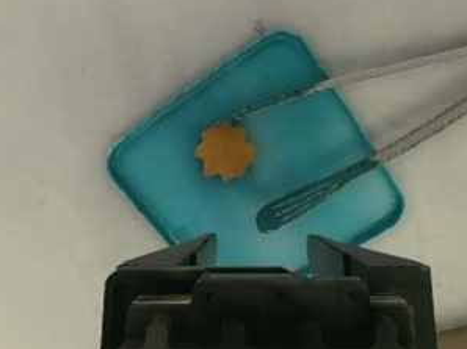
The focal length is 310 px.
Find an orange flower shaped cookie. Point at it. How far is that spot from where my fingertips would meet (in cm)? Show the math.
Where the fingertips would meet: at (262, 260), depth ≈ 17.9 cm
Orange flower shaped cookie: at (218, 155), depth ≈ 23.3 cm
Ahead = object depth − fingertip depth = 23.3 − 17.9 = 5.4 cm
Right of the fingertips ≈ -3.0 cm
Down from the fingertips ≈ -5.8 cm
Straight-line distance = √(ahead² + right² + down²) = √(5.4² + (-3.0)² + (-5.8)²) = 8.5 cm
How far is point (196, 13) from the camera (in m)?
0.228
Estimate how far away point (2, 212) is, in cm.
26.8
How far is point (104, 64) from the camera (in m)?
0.238
